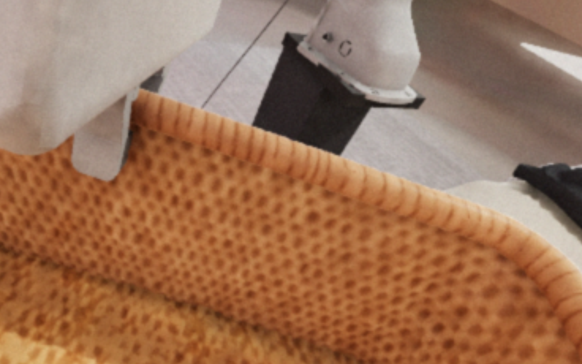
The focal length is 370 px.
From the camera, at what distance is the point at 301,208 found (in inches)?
6.48

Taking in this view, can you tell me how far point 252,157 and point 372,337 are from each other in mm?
133

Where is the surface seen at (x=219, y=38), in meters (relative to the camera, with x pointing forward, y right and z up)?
(1.890, -0.375, 0.702)

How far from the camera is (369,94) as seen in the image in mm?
615

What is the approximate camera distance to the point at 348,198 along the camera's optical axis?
16.2 cm

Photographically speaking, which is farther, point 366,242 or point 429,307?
point 429,307

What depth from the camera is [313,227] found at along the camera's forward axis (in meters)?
0.172

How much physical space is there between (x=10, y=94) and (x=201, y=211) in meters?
0.128

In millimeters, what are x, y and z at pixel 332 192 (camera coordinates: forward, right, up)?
(160, 15, -5)

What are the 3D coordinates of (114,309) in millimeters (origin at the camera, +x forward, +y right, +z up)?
(184, -96, -70)

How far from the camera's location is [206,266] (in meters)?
0.189

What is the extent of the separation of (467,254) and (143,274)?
6.16 inches

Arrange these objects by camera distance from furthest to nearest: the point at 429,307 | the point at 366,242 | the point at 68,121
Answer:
the point at 429,307
the point at 366,242
the point at 68,121

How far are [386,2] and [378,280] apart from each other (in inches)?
21.28

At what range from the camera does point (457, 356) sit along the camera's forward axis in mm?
181

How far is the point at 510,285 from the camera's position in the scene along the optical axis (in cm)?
17.1

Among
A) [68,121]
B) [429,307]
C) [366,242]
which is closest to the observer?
[68,121]

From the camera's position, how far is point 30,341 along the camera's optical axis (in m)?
0.154

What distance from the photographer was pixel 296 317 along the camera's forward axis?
209 mm

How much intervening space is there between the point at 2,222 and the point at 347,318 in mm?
194

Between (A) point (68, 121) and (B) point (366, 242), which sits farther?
(B) point (366, 242)

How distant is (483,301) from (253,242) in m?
0.101
